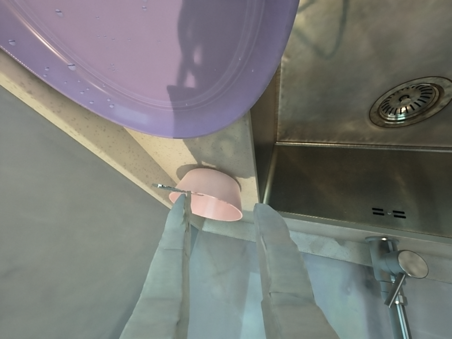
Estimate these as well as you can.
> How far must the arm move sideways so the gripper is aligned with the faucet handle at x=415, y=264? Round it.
30 cm to the right or so.
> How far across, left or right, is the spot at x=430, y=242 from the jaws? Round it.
36 cm to the right to line up with the spot at x=430, y=242.
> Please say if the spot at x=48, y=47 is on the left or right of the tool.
left
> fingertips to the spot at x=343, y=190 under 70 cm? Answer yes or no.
yes
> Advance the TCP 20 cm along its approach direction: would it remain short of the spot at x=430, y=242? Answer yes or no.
no
